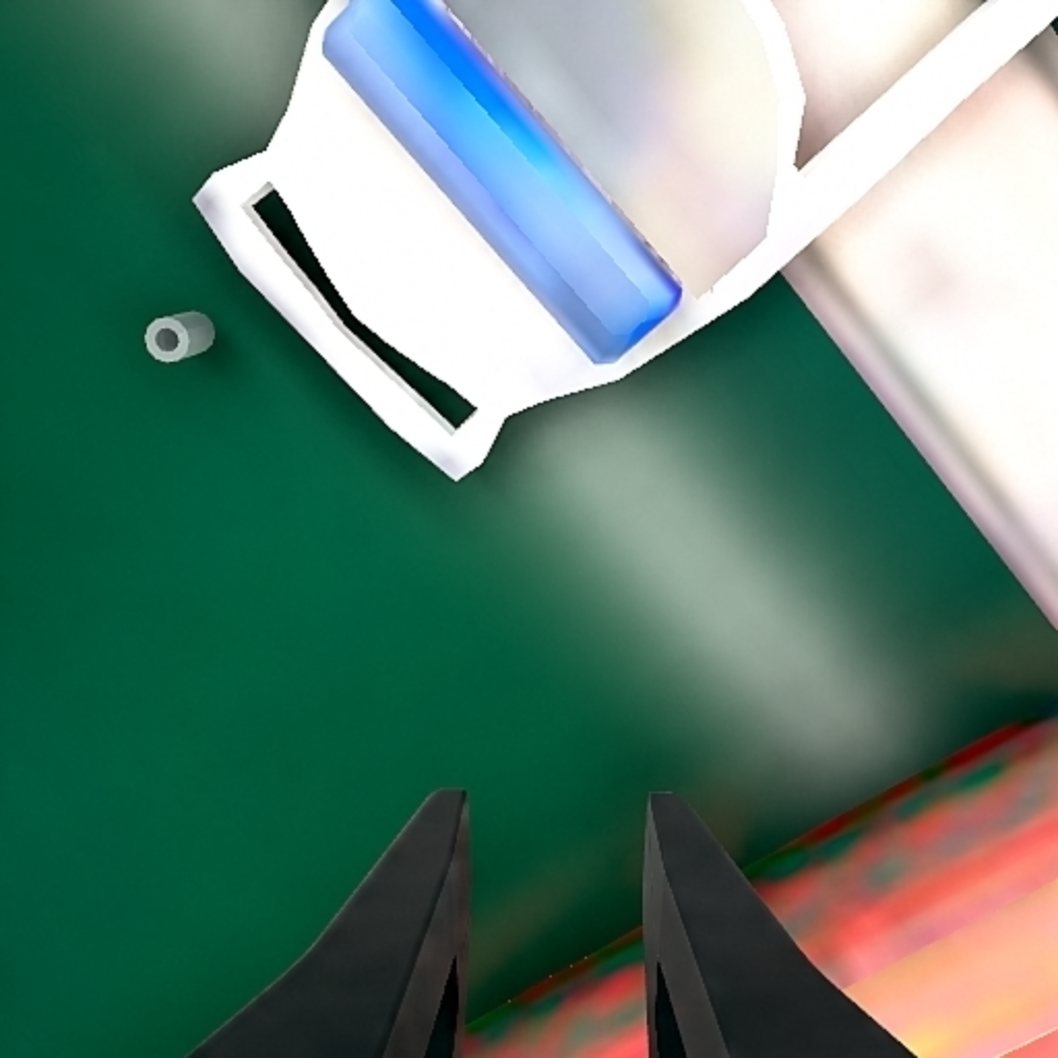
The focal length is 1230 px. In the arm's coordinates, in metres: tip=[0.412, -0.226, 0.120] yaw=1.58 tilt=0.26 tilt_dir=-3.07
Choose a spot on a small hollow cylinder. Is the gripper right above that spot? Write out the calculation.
Small hollow cylinder: at (164, 341)
Going straight down, the gripper lands at: (563, 665)
Gap right in the picture: about -0.047 m
Gap up in the picture: about 0.042 m
Picture right, in the arm's axes = (cos(yaw), sin(yaw)) = (cos(1.58), sin(1.58)) = (-0.009, 1.000)
Picture up, in the arm's axes = (-sin(yaw), cos(yaw)) = (-1.000, -0.009)
Move = gap right * picture right + gap up * picture up = -0.047 * (-0.009, 1.000) + 0.042 * (-1.000, -0.009) = (-0.042, -0.047) m
Target = tip + move = (0.412, -0.226) + (-0.042, -0.047) = (0.370, -0.273) m
Distance to move = sqrt((-0.042)^2 + (-0.047)^2) = 0.063 m
Lined up (within 0.02 m)? 0.063 >= 0.02, so no
